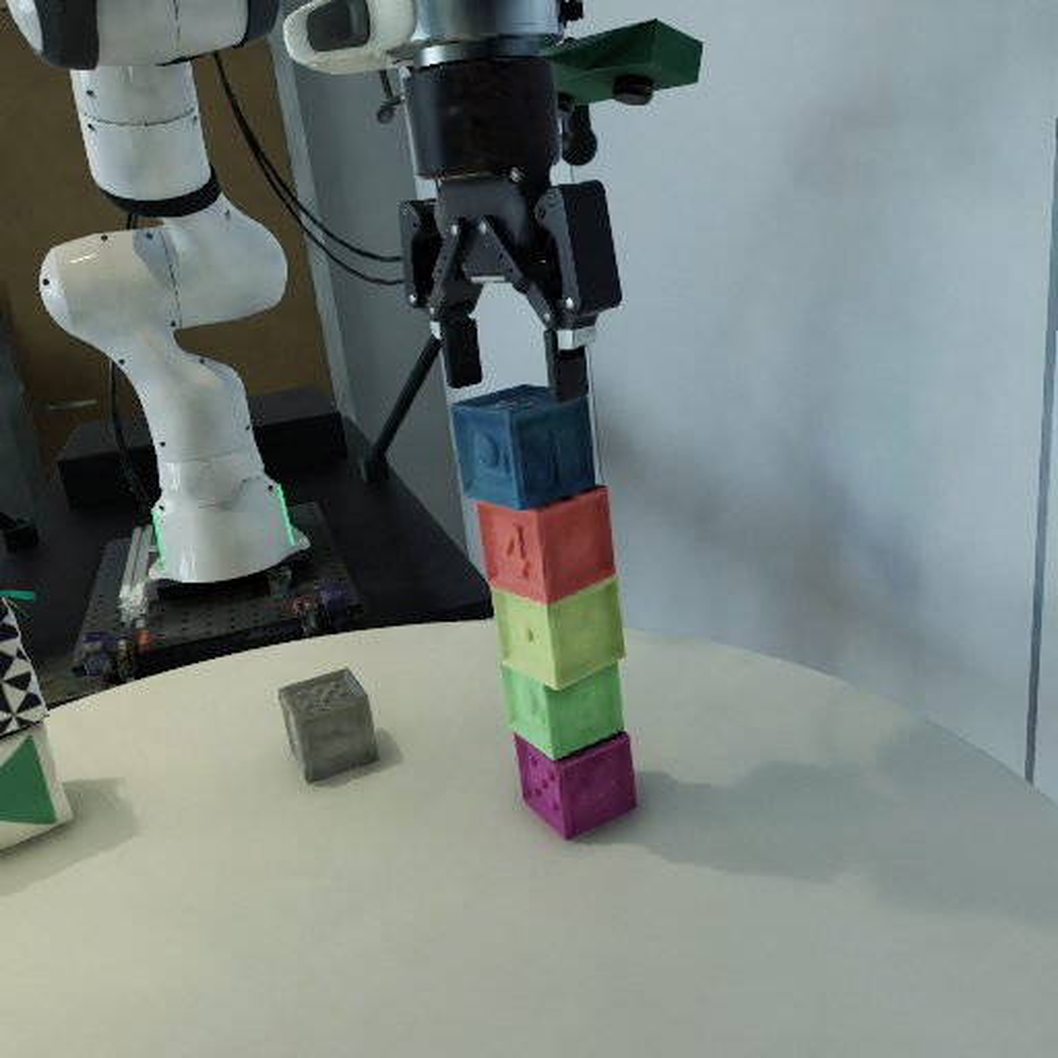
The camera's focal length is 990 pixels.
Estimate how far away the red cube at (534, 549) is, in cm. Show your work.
True size ≈ 7.4 cm
Opposite edges: (483, 556), (611, 539)
Apparent size = √((611 − 483)² + (556 − 539)²) = 129 px
Depth = focal length × true size ÷ apparent size = 990 × 7.4 ÷ 129 = 56.8 cm
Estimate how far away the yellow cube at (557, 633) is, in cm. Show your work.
True size ≈ 7.4 cm
Opposite edges: (498, 640), (621, 627)
Apparent size = √((621 − 498)² + (640 − 627)²) = 124 px
Depth = focal length × true size ÷ apparent size = 990 × 7.4 ÷ 124 = 59.1 cm
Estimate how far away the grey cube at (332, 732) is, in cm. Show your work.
True size ≈ 7.5 cm
Opposite edges: (314, 678), (346, 772)
Apparent size = √((346 − 314)² + (772 − 678)²) = 99 px
Depth = focal length × true size ÷ apparent size = 990 × 7.5 ÷ 99 = 75.0 cm
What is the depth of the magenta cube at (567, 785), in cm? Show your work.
True size ≈ 7.4 cm
Opposite edges: (521, 786), (634, 784)
Apparent size = √((634 − 521)² + (786 − 784)²) = 113 px
Depth = focal length × true size ÷ apparent size = 990 × 7.4 ÷ 113 = 64.8 cm
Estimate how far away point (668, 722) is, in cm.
72.0
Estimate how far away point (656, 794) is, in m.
0.637
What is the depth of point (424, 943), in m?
0.533
